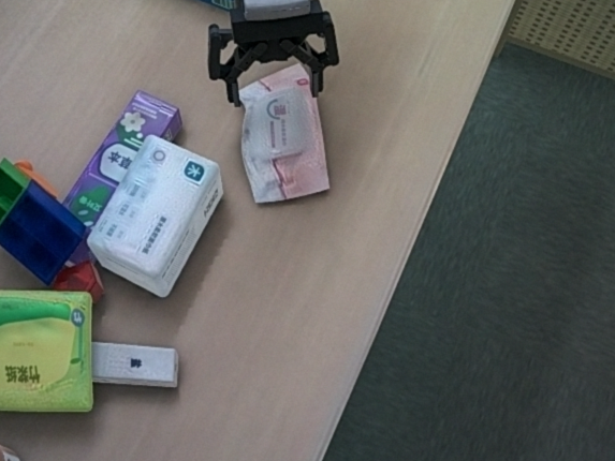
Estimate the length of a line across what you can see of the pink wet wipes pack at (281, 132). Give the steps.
Physical span ≈ 9.8 cm
Opposite edges: (241, 140), (320, 126)
Span in the image = sqrt((320 - 241)^2 + (140 - 126)^2) = 80 px
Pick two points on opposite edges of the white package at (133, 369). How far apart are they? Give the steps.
Physical span ≈ 4.1 cm
Opposite edges: (132, 384), (135, 345)
Span in the image = sqrt((135 - 132)^2 + (384 - 345)^2) = 39 px
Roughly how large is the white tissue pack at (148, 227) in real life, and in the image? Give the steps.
Physical span ≈ 15.5 cm
Opposite edges: (122, 276), (189, 152)
Span in the image = sqrt((189 - 122)^2 + (276 - 152)^2) = 141 px
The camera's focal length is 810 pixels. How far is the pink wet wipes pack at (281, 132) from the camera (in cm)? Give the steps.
Distance = focal length * physical span / span in the image = 810 * 9.8 / 80 = 99.2 cm
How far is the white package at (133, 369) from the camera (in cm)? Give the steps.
Distance = focal length * physical span / span in the image = 810 * 4.1 / 39 = 85.2 cm
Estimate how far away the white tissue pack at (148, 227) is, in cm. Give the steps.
Distance = focal length * physical span / span in the image = 810 * 15.5 / 141 = 89.0 cm
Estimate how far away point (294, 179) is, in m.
0.953
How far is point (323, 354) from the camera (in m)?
0.878
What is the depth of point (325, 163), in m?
0.966
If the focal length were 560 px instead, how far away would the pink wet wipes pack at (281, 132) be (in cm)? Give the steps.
Distance = focal length * physical span / span in the image = 560 * 9.8 / 80 = 68.6 cm
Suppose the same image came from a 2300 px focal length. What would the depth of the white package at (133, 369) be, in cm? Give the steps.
Distance = focal length * physical span / span in the image = 2300 * 4.1 / 39 = 241.8 cm
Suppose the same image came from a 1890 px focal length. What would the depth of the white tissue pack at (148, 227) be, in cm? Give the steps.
Distance = focal length * physical span / span in the image = 1890 * 15.5 / 141 = 207.8 cm
